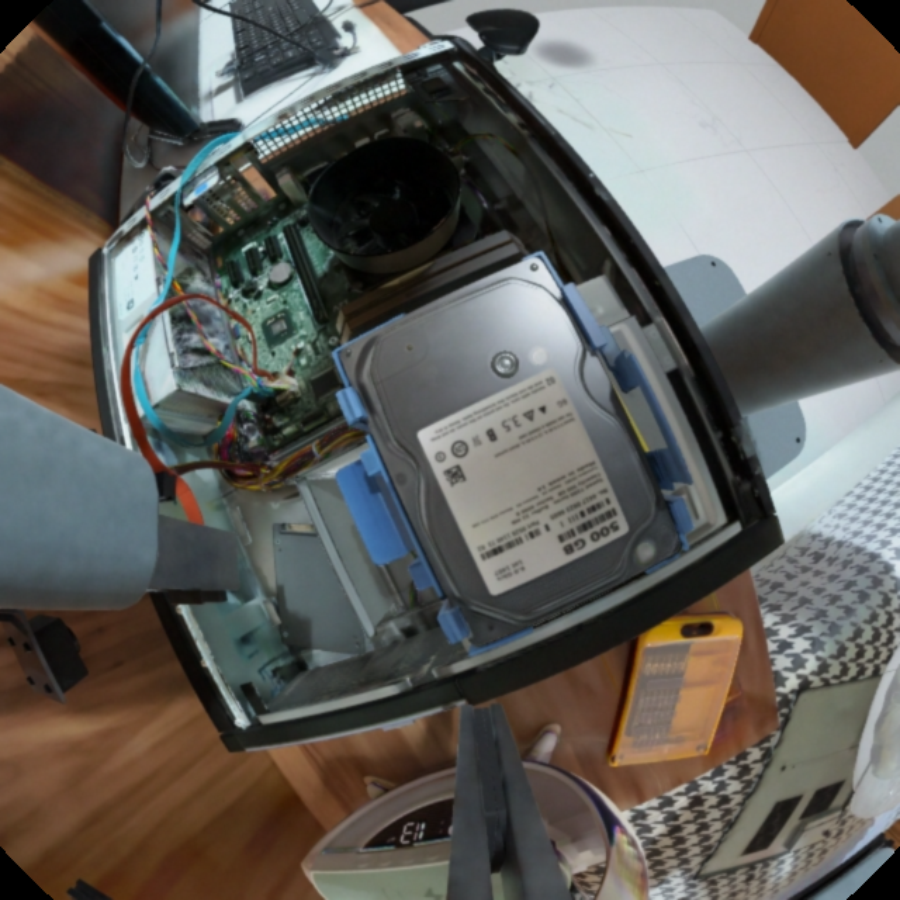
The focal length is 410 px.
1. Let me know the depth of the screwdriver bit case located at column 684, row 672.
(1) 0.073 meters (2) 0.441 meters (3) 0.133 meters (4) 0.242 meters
(4)
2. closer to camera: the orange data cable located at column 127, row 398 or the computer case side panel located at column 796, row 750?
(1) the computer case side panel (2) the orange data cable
(2)
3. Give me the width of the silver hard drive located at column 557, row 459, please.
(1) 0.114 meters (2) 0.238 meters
(1)
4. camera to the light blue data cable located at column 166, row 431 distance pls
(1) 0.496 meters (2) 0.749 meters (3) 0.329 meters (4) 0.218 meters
(4)
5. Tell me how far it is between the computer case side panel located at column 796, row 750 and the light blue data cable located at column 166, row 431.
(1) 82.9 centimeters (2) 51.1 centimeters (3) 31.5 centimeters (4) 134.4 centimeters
(1)
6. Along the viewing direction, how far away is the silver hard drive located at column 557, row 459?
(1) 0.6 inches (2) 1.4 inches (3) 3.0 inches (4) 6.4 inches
(4)
